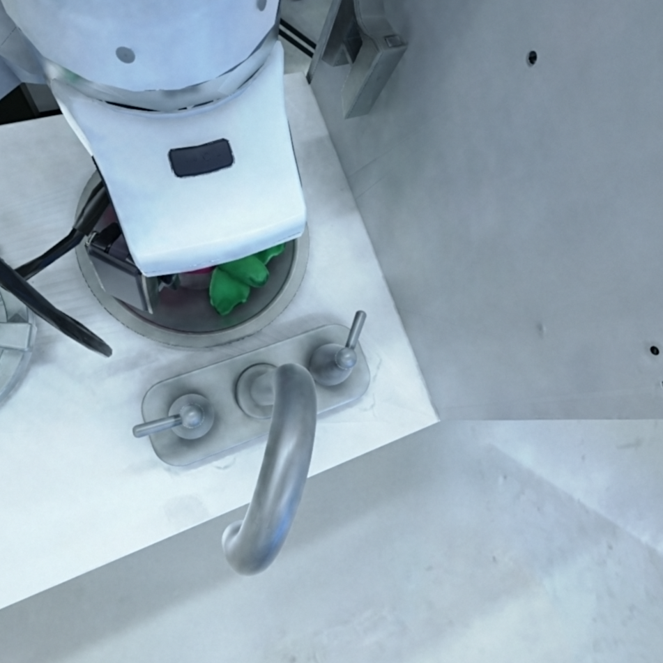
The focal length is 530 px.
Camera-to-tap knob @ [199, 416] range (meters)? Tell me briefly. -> Depth: 0.300m.
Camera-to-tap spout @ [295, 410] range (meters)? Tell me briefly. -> Depth: 0.222m.
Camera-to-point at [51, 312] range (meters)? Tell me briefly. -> Depth: 0.143m.
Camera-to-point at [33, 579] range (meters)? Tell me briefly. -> Depth: 0.322m.
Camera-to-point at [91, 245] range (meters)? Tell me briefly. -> Depth: 0.260m.
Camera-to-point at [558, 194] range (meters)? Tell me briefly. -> Depth: 0.229m.
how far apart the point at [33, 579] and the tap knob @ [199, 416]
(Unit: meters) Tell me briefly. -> 0.151m
